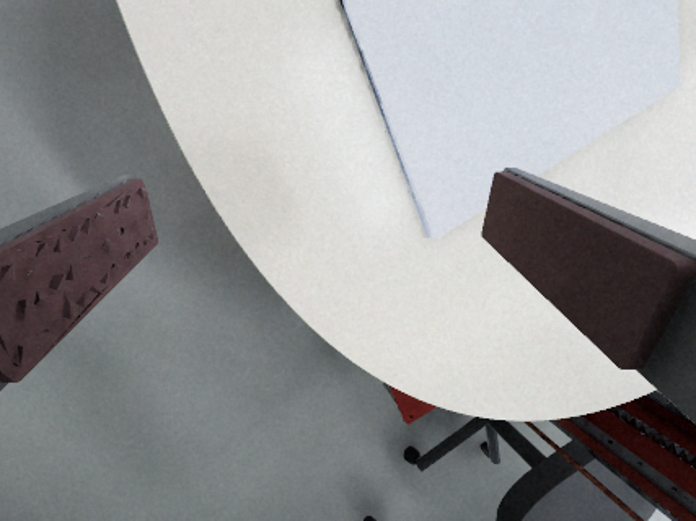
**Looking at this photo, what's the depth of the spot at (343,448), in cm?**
119.7 centimeters

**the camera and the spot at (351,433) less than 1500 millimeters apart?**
yes

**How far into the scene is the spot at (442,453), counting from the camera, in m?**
1.226 meters

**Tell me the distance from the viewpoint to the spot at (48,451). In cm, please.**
83.6 centimeters

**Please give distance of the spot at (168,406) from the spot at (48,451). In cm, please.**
30.5 centimeters

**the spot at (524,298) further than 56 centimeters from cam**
no

